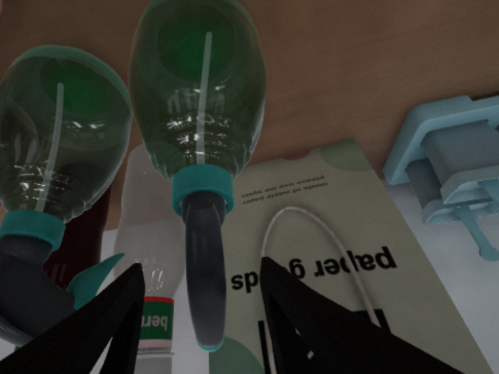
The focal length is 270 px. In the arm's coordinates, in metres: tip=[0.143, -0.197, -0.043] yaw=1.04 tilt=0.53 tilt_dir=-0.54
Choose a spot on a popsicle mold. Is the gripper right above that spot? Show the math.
Popsicle mold: at (493, 149)
Going straight down, the gripper lands at: (200, 217)
Gap right in the image: about 0.251 m
Gap up in the image: about -0.054 m, after correcting for the viewing angle (in raw pixels, the point is above the landing spot)
Image right, in the arm's axes = (cos(yaw), sin(yaw)) = (cos(1.04), sin(1.04)) = (0.506, 0.862)
Image up, in the arm's axes = (-sin(yaw), cos(yaw)) = (-0.862, 0.506)
Move = gap right * image right + gap up * image up = 0.251 * (0.506, 0.862) + (-0.054) * (-0.862, 0.506) = (0.174, 0.189) m
Goal = tip + move = (0.143, -0.197) + (0.174, 0.189) = (0.317, -0.008) m
Length of the move = sqrt(0.174^2 + 0.189^2) = 0.257 m
Lined up (within 0.02 m)? 0.257 >= 0.02, so no
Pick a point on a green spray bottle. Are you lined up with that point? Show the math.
Green spray bottle: at (209, 106)
Going straight down, the gripper lands at: (200, 217)
Gap right in the image: about 0.006 m
Gap up in the image: about 0.033 m
Image right, in the arm's axes = (cos(yaw), sin(yaw)) = (cos(1.04), sin(1.04)) = (0.506, 0.862)
Image up, in the arm's axes = (-sin(yaw), cos(yaw)) = (-0.862, 0.506)
Move = gap right * image right + gap up * image up = 0.006 * (0.506, 0.862) + 0.033 * (-0.862, 0.506) = (-0.025, 0.022) m
Goal = tip + move = (0.143, -0.197) + (-0.025, 0.022) = (0.118, -0.175) m
Length of the move = sqrt((-0.025)^2 + 0.022^2) = 0.033 m
Lined up (within 0.02 m)? 0.033 >= 0.02, so no
